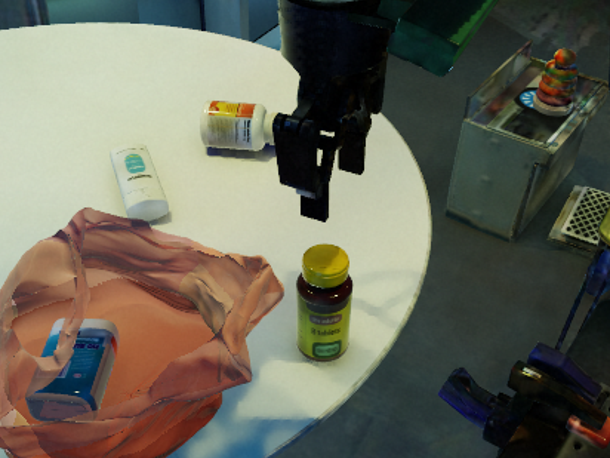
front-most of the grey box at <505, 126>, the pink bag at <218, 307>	the pink bag
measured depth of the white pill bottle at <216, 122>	0.97 meters
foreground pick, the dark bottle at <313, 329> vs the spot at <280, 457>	the dark bottle at <313, 329>
